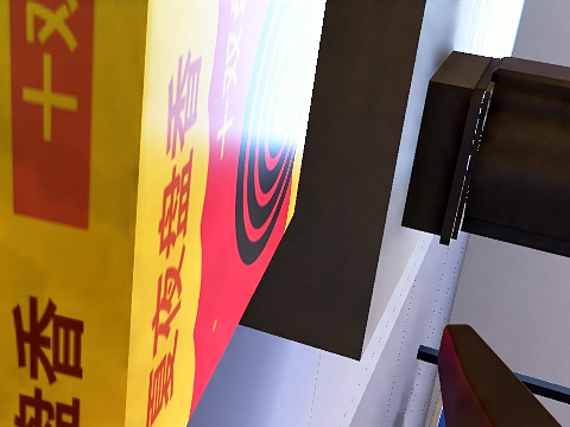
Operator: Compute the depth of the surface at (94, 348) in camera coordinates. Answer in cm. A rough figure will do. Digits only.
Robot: 10
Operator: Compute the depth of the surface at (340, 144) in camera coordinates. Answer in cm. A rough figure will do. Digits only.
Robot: 27
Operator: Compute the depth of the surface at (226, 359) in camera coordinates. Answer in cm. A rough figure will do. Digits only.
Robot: 50
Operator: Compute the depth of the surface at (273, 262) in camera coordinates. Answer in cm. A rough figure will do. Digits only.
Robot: 30
